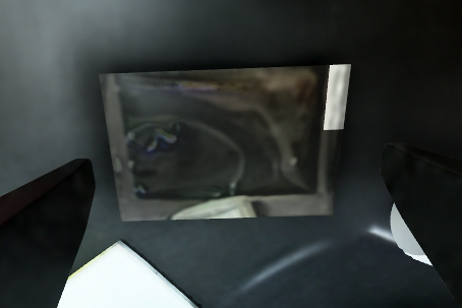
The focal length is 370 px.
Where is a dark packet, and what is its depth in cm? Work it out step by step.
Pixel: (246, 118)
Edge pixels: (110, 148), (341, 139)
Size in pixels = √((341 − 110)² + (148 − 139)²) = 231 px
Physical size ≈ 8.2 cm
Distance = focal length × physical size / size in pixels = 370 × 8.2 / 231 = 13.1 cm
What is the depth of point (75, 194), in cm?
9.7
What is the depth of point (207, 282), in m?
0.163
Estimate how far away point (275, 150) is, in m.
0.130
